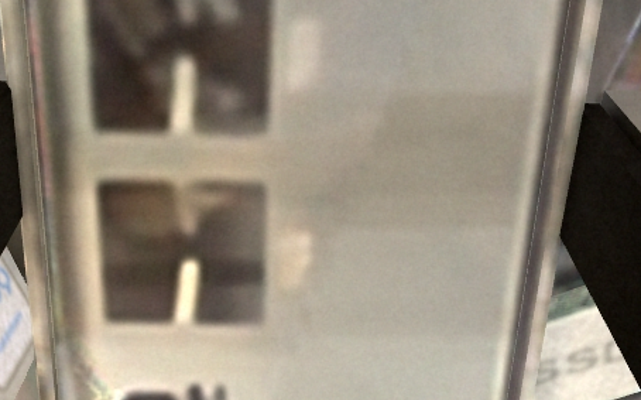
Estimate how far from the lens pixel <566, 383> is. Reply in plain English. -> About 14.9cm.
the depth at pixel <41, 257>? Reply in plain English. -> About 8.4cm.
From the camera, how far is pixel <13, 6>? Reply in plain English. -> It's about 7.4cm away.
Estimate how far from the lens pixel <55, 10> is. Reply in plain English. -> Pixel <55, 10> sits about 7.6cm away.
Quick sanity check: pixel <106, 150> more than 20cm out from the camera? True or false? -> False
